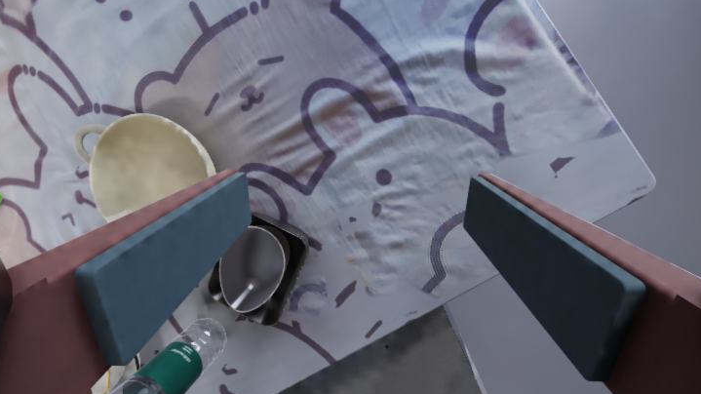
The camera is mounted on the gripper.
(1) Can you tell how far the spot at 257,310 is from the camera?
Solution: I'd estimate 37.3 cm.
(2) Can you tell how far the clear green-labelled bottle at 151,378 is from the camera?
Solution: I'd estimate 31.8 cm.
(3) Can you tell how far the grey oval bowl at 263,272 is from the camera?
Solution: I'd estimate 39.3 cm.
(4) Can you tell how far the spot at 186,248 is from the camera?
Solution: I'd estimate 6.4 cm.
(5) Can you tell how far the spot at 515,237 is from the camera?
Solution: I'd estimate 6.8 cm.
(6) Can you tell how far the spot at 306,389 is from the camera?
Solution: I'd estimate 83.0 cm.
